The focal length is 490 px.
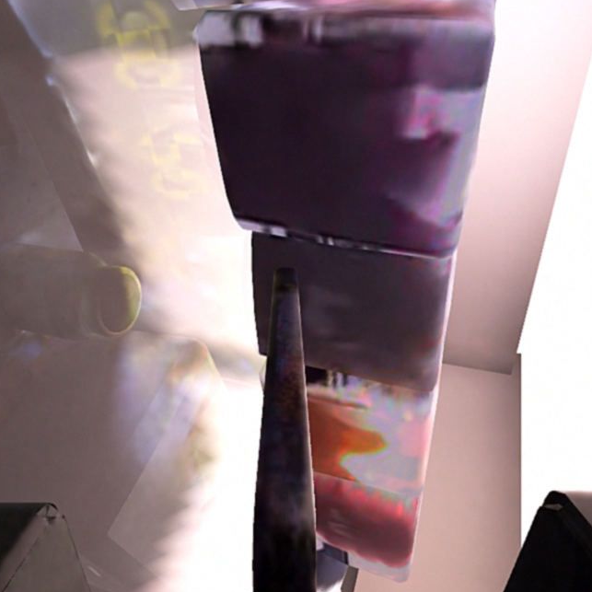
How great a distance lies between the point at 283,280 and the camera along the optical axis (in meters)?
0.204

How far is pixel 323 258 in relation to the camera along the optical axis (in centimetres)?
33.0

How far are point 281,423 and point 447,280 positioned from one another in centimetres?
22.8

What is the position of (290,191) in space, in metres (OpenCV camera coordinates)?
(-0.003, -0.060, 0.284)

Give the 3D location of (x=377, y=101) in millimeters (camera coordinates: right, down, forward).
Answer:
(39, -92, 233)

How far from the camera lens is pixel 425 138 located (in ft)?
0.769

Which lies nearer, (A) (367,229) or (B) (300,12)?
(B) (300,12)

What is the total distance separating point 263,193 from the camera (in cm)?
29.2

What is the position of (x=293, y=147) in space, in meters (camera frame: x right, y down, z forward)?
(-0.001, -0.080, 0.266)

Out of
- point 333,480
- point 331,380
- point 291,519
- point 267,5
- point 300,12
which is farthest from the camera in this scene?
point 333,480

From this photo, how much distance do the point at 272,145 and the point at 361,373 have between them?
0.591ft

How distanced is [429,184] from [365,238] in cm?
5.1

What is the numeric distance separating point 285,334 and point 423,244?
5.80 inches

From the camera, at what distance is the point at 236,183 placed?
296mm

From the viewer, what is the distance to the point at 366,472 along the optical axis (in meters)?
0.420

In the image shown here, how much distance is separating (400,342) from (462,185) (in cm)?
12.6

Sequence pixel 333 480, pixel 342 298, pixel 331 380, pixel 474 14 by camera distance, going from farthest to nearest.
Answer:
pixel 333 480 > pixel 331 380 > pixel 342 298 > pixel 474 14

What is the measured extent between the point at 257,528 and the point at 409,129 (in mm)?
203

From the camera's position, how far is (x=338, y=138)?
252mm

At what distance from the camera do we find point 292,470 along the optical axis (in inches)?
3.55

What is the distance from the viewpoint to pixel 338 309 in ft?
1.128

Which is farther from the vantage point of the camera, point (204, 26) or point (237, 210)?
point (237, 210)

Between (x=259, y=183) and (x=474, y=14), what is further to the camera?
(x=259, y=183)
